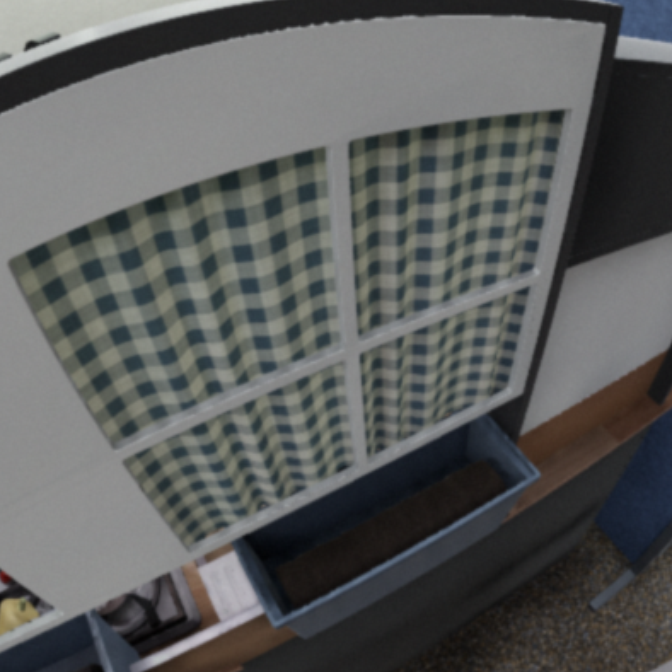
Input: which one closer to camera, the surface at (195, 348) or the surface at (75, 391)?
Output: surface at (75, 391)
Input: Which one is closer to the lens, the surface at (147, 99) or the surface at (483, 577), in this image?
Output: surface at (147, 99)
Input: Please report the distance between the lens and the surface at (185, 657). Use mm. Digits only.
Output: 396
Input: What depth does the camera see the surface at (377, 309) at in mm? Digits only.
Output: 293
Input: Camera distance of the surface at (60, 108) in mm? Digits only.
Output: 144
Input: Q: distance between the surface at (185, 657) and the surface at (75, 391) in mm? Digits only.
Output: 324
